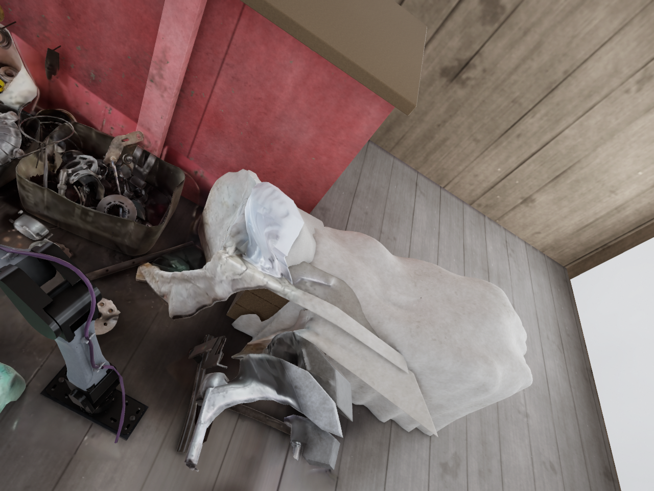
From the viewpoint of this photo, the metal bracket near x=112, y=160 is 1138 mm away.
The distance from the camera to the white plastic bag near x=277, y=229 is 896 mm.
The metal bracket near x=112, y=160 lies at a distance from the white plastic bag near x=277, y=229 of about 579 mm.
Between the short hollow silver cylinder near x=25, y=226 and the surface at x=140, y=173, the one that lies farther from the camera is the surface at x=140, y=173.
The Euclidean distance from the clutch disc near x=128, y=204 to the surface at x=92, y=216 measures 97 mm.
